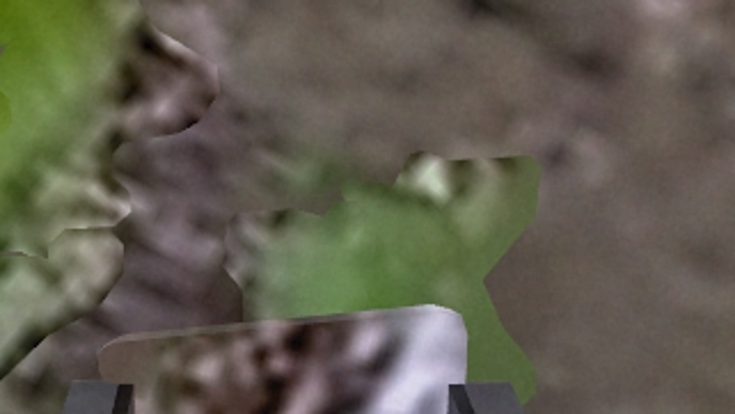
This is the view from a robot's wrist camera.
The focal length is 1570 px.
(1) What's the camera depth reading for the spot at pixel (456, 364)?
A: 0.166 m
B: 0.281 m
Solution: A: 0.166 m
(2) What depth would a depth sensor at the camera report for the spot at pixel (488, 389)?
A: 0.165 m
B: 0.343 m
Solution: A: 0.165 m
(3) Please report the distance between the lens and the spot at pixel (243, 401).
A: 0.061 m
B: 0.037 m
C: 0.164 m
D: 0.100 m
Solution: C: 0.164 m
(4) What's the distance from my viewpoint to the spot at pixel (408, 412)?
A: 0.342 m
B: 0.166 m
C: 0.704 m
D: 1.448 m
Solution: B: 0.166 m
